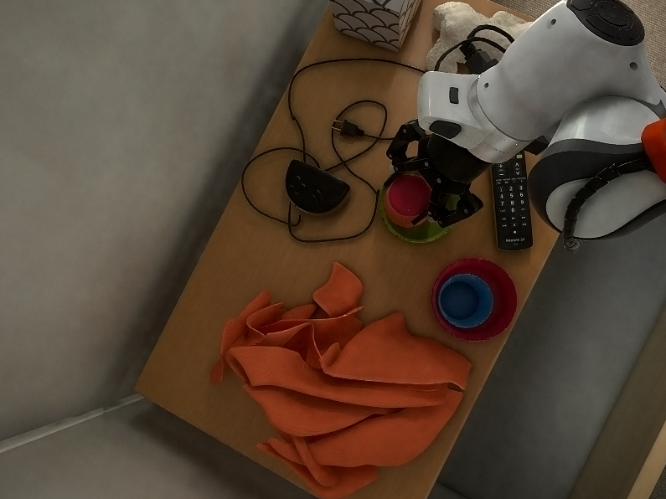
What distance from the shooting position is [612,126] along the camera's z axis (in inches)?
19.13

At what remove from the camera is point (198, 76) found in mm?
741

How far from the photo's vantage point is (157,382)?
0.895m

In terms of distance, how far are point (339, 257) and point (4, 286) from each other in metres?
0.462

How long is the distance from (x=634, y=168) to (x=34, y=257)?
1.903 ft

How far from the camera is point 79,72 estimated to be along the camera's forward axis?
0.529 metres

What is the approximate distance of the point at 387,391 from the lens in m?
0.749

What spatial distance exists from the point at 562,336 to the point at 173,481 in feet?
2.383

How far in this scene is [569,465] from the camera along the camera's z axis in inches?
41.09

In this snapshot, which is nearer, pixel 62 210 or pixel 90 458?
pixel 62 210

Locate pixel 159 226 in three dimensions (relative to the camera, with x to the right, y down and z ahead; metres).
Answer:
(-0.260, -0.035, 0.843)

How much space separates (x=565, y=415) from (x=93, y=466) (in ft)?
2.653

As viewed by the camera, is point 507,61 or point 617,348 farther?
point 617,348

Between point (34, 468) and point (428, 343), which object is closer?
point (34, 468)

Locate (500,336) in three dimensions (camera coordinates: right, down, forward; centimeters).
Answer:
(24.7, 12.8, 84.3)

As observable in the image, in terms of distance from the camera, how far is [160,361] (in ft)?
2.943

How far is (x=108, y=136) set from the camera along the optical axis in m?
0.621
